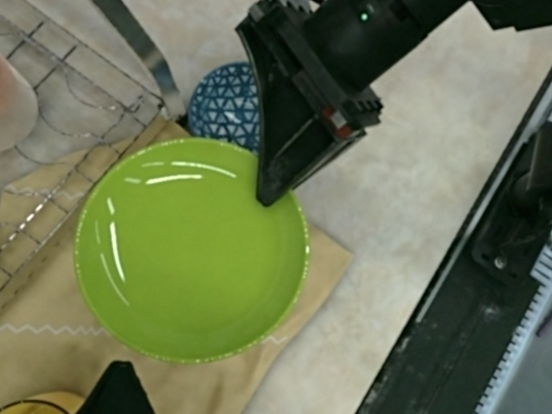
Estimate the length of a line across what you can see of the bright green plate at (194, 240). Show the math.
Real size ≈ 15.3 cm
Edges: (108, 171), (272, 331)
Apparent size = √((272 - 108)² + (331 - 171)²) = 229 px
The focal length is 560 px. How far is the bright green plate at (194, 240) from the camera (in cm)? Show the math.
Distance = focal length × real size / apparent size = 560 × 15.3 / 229 = 37.4 cm
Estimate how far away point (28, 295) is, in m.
0.546
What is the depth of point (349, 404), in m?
0.604
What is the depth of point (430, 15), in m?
0.326
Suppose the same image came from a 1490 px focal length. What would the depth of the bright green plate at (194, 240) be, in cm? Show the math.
Distance = focal length × real size / apparent size = 1490 × 15.3 / 229 = 99.6 cm
